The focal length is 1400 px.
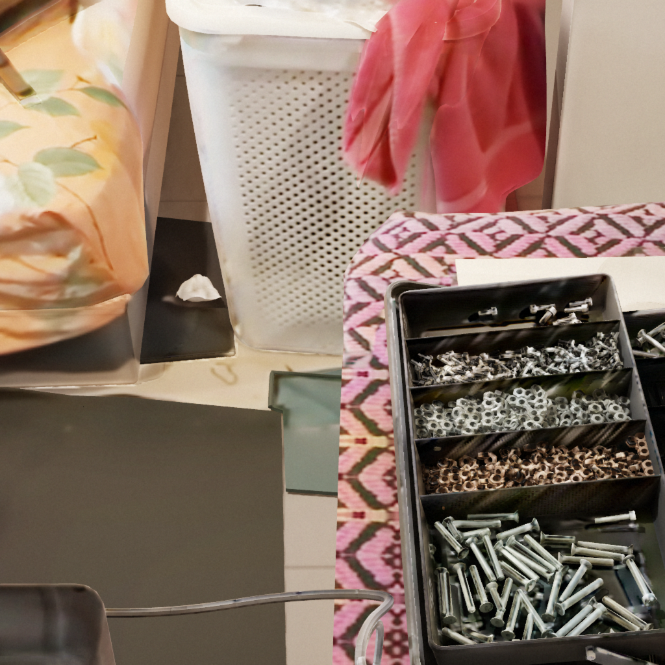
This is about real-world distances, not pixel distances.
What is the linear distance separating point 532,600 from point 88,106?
1446 millimetres

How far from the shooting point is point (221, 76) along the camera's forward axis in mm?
1800

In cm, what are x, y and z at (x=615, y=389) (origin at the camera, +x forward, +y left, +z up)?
(86.7, -17.5, -3.5)

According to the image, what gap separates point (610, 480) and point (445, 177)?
1.11 metres

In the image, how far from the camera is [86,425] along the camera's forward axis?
6.719 feet

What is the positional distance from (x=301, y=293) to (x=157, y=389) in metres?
0.26

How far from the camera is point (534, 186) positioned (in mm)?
2480

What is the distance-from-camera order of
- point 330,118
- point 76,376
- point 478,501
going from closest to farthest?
point 478,501, point 330,118, point 76,376

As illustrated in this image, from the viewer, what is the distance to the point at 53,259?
6.408 ft

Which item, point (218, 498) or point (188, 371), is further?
point (188, 371)

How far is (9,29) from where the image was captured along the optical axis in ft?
7.05

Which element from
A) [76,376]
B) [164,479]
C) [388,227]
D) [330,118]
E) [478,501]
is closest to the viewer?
[478,501]

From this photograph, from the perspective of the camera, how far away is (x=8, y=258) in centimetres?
195.3

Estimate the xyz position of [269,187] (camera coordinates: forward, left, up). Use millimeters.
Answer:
(1932, 86, 200)

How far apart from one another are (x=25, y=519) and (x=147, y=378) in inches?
12.27

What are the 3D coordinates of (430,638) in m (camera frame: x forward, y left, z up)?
(0.728, -0.051, -0.159)

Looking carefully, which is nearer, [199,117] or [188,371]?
[199,117]

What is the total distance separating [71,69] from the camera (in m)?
2.11

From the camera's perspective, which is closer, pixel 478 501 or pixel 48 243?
pixel 478 501

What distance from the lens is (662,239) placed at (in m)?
1.16

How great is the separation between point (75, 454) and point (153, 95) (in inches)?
25.45

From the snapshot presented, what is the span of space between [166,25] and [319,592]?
75.65 inches

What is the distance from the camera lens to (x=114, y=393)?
2.10 meters
